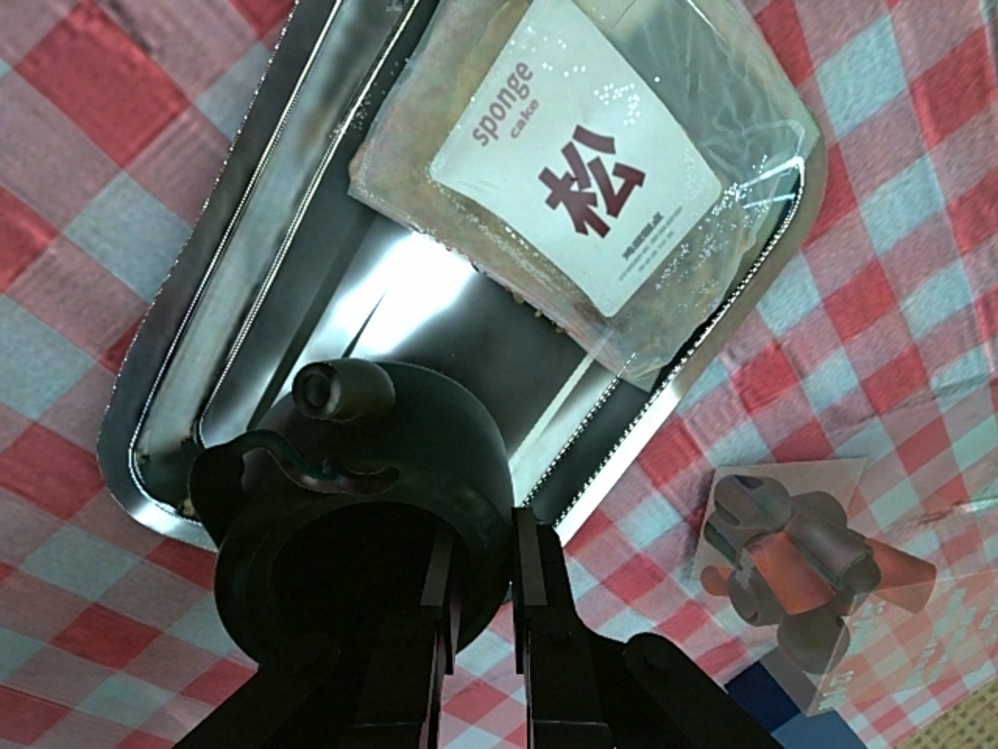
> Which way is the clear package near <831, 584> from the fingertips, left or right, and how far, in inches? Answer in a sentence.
The sideways correction needed to align the end effector with the clear package near <831, 584> is 5.2 in to the right.
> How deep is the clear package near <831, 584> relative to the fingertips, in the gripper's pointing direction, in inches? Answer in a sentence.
The approach depth from the fingertips to the clear package near <831, 584> is about 1.0 in.
